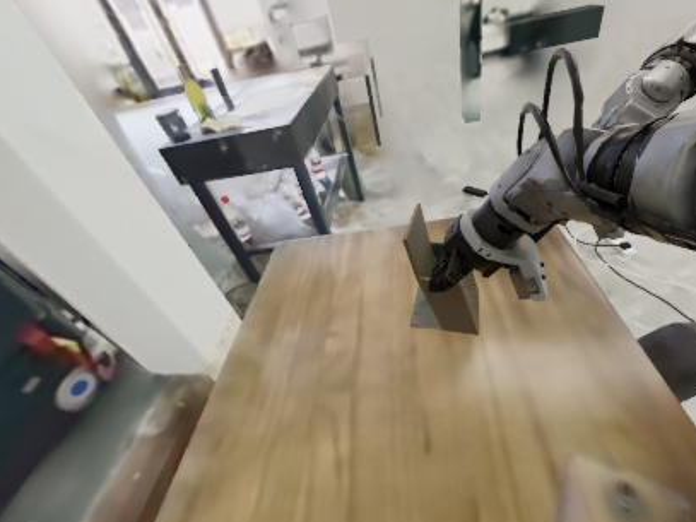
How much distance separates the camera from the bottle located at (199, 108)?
About 52.2 in.
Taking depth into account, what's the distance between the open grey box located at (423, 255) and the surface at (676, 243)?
About 11.0 in.
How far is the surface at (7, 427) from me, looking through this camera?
About 38.1 in.
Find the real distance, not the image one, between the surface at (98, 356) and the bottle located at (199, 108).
About 37.5 in.
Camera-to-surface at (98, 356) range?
About 47.2 in.
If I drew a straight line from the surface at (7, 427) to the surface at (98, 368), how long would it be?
About 9.8 in.
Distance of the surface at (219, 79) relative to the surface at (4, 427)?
About 51.7 in.
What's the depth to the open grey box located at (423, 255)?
About 16.3 in.
